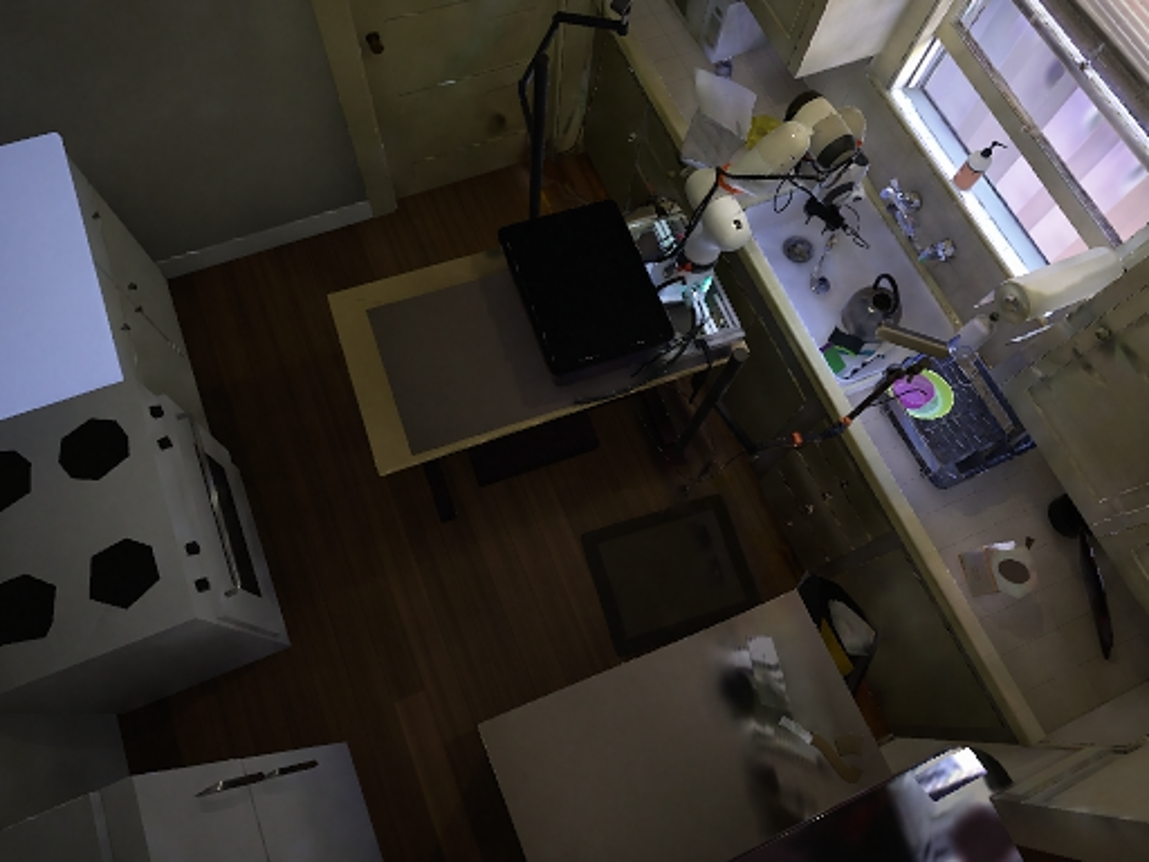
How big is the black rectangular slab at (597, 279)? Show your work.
Actual size ≈ 39.1 cm
Endpoints: (525, 308), (643, 262)
Size in pixels = √((643 - 525)² + (308 - 262)²) = 127 px
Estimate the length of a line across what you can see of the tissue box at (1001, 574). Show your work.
Actual size ≈ 13.3 cm
Endpoints: (995, 543), (1005, 592)
Size in pixels = √((1005 - 995)² + (592 - 543)²) = 50 px
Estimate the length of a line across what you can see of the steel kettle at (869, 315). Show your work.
Actual size ≈ 21.9 cm
Endpoints: (851, 334), (897, 288)
Size in pixels = √((897 - 851)² + (334 - 288)²) = 65 px
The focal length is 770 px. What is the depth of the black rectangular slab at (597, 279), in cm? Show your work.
Depth = focal length · actual size / size in pixels = 770 · 39.1 / 127 = 237.1 cm
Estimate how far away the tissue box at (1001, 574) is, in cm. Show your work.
Depth = focal length · actual size / size in pixels = 770 · 13.3 / 50 = 204.8 cm
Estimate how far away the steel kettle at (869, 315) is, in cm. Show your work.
Depth = focal length · actual size / size in pixels = 770 · 21.9 / 65 = 259.4 cm
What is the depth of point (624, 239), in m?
2.329
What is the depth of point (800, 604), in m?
2.156
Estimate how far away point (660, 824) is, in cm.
193.8
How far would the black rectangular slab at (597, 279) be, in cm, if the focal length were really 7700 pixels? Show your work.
Depth = focal length · actual size / size in pixels = 7700 · 39.1 / 127 = 2370.6 cm
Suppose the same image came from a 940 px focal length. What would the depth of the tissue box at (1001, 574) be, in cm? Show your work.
Depth = focal length · actual size / size in pixels = 940 · 13.3 / 50 = 250.0 cm
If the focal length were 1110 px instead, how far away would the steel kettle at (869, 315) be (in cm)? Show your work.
Depth = focal length · actual size / size in pixels = 1110 · 21.9 / 65 = 374.0 cm
